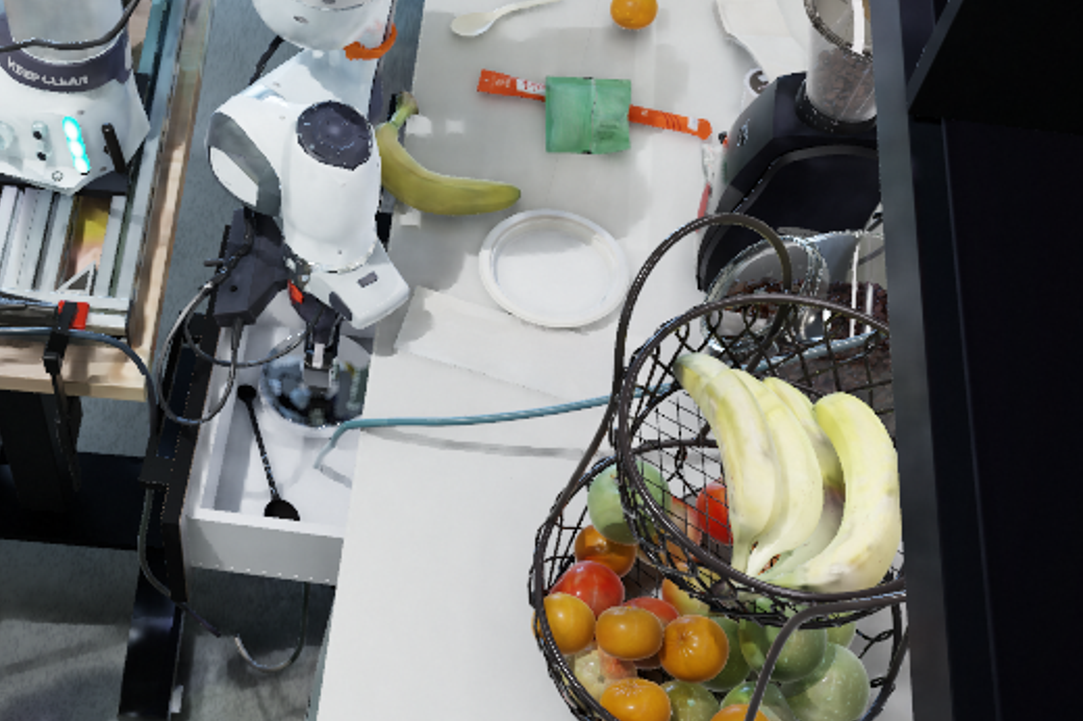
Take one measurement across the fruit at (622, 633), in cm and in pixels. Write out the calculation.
Real span ≈ 5.4 cm
Edges: (596, 633), (663, 633)
Span in the image = 663 - 596 = 67 px
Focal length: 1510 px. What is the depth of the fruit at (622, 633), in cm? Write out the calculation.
Distance = focal length * real span / span in the image = 1510 * 5.4 / 67 = 121.7 cm
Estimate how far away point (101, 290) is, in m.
1.496
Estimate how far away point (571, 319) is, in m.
1.484
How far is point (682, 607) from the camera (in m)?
1.286
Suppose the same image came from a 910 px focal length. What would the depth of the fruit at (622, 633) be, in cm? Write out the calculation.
Distance = focal length * real span / span in the image = 910 * 5.4 / 67 = 73.3 cm
